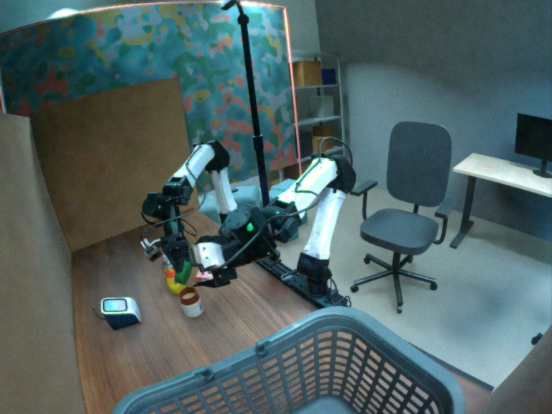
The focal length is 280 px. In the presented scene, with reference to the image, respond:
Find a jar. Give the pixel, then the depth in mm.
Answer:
(191, 306), 808 mm

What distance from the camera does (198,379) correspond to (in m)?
0.35

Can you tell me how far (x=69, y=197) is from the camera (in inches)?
47.36

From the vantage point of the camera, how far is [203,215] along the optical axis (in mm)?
1562

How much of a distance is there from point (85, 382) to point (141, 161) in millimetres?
1134

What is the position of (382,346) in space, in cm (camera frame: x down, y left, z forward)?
(21.3, -16.4, 38.0)

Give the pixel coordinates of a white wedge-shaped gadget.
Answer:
[113, 314]

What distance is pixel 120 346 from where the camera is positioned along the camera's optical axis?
28.10 inches

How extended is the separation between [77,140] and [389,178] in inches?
77.03

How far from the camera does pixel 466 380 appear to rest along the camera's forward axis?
19.35 inches

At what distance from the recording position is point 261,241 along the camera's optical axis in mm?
580

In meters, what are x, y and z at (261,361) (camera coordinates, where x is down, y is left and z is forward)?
(0.241, 0.023, 0.400)

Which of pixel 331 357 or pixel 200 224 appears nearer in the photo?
pixel 331 357

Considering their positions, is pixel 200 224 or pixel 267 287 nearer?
pixel 267 287

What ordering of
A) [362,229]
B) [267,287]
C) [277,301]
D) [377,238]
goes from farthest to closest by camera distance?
[362,229], [377,238], [267,287], [277,301]

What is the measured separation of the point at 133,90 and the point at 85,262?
0.90 m

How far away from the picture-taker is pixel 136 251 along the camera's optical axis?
125.1 cm

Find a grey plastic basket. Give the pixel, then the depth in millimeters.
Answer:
[328,319], 446 millimeters

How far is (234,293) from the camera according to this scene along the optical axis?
0.93m

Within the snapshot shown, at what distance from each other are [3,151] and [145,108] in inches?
33.28
